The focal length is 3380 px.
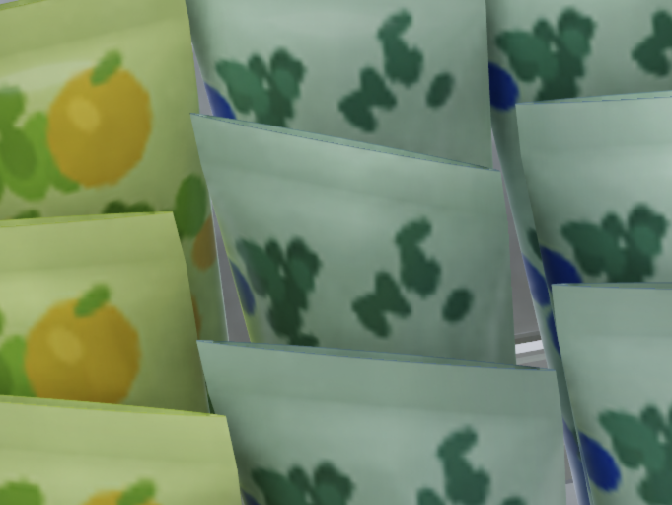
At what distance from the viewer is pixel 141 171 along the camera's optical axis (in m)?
0.390

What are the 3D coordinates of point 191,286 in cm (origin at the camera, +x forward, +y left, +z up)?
(40.2, 1.7, -0.4)

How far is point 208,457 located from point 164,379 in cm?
3.3

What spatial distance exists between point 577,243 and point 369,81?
37 mm

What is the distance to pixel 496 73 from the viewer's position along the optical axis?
1.280 feet

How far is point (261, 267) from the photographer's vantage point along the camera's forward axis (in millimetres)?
367

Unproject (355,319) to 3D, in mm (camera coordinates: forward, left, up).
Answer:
(363, -2, -7)

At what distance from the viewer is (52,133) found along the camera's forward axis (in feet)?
1.265

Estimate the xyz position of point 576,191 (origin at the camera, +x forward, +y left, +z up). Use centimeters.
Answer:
(35.8, -2.6, 0.6)

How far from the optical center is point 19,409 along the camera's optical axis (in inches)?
12.97

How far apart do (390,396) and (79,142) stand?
72 mm

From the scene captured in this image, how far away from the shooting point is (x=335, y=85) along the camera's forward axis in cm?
38.6

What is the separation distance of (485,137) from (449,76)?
0.40 inches

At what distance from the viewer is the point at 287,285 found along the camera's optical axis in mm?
366

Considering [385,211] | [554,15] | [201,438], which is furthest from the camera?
[554,15]

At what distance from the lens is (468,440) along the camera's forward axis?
12.93 inches

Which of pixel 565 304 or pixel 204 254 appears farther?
pixel 204 254

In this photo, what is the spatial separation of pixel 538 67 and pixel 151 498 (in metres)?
0.083

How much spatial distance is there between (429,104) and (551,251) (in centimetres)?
3.0

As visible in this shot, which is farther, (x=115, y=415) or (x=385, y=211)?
(x=385, y=211)

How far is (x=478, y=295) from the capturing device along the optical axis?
1.171 ft

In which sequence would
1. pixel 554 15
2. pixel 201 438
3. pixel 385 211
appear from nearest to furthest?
pixel 201 438 → pixel 385 211 → pixel 554 15
